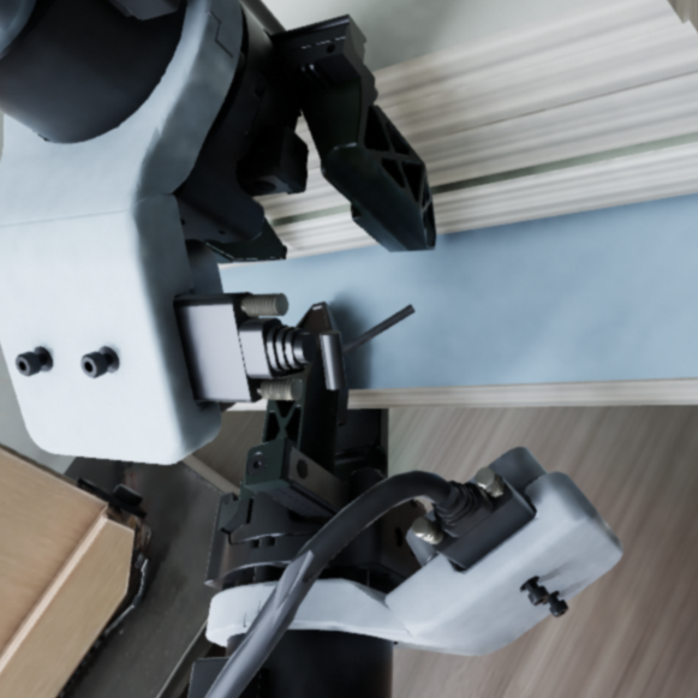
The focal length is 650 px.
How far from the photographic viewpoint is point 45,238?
139 millimetres

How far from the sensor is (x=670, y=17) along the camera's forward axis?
0.154 m

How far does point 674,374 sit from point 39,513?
309 millimetres

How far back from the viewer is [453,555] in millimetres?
149

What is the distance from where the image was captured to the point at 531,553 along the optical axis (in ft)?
0.490

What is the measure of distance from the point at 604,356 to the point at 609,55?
79mm

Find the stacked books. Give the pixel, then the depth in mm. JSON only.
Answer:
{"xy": [672, 96], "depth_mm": 172}

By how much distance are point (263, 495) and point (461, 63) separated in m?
0.135

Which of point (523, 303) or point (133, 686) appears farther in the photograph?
point (133, 686)

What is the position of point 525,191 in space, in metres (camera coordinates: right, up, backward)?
(0.058, 0.051, -0.211)

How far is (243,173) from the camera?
0.529 feet

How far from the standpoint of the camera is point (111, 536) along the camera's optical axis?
348 millimetres

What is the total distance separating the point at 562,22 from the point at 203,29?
8.8 centimetres

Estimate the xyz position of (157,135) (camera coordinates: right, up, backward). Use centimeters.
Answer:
(-3.8, 4.3, -13.5)

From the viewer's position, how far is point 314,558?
0.128 m

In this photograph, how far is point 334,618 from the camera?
165mm

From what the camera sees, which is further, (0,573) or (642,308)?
(0,573)

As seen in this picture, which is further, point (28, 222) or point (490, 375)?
point (490, 375)
